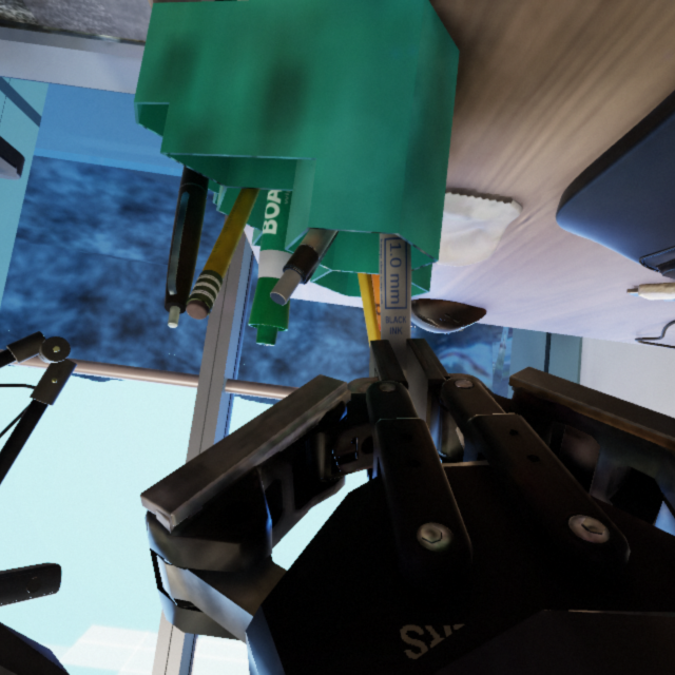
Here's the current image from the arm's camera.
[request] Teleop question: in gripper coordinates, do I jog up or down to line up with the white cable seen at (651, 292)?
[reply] down
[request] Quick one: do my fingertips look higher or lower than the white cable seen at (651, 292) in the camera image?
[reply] lower
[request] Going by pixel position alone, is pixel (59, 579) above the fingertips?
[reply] no
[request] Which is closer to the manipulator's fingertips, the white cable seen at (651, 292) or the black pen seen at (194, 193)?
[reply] the black pen
